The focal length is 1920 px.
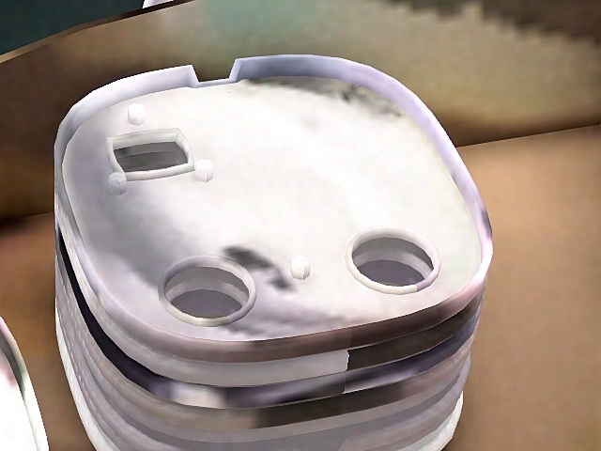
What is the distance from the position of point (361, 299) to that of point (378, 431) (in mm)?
38

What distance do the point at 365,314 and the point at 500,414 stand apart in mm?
78

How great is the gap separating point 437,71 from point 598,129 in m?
0.07

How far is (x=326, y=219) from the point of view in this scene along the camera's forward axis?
51.2 centimetres

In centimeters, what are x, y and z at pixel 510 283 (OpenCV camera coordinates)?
(6.4, 1.8, 58.6)

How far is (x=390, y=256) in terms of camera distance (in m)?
0.52

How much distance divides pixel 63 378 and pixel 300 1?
13.3cm

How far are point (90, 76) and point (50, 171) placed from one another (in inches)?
1.35

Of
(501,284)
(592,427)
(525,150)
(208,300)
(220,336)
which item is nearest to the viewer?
(220,336)

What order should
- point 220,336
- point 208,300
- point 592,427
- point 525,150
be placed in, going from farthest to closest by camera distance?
1. point 525,150
2. point 592,427
3. point 208,300
4. point 220,336

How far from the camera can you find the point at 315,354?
486 millimetres

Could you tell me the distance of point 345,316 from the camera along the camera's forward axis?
486mm

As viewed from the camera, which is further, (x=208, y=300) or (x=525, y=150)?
(x=525, y=150)

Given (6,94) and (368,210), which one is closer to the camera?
(368,210)

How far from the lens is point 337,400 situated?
1.606 feet

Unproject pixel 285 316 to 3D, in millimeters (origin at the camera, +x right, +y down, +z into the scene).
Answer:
(-4, 23, 484)

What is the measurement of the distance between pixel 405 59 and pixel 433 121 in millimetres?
71

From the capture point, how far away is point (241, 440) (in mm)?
495

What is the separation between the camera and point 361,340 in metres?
0.48

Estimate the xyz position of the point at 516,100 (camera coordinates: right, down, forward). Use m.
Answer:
(0.071, -0.041, 0.629)

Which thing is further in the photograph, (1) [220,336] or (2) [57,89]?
(2) [57,89]

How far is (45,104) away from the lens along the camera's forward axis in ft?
1.85

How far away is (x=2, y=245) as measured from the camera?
1.901 ft
